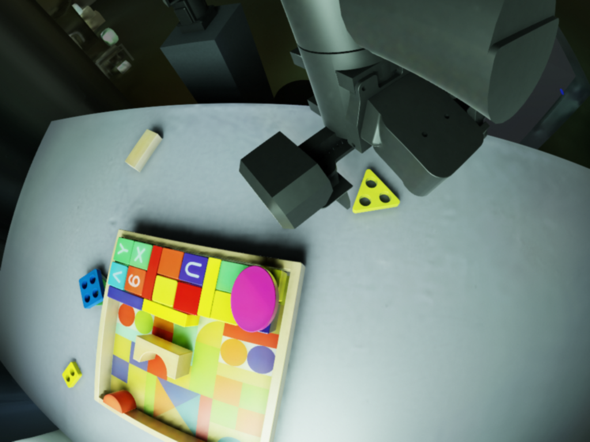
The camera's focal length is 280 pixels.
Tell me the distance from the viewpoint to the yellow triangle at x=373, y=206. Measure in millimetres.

approximately 279 millimetres

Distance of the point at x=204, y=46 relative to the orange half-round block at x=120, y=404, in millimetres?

approximately 596 millimetres

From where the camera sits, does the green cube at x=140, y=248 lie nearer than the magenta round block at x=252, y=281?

no

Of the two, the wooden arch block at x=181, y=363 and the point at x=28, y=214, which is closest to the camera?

the wooden arch block at x=181, y=363

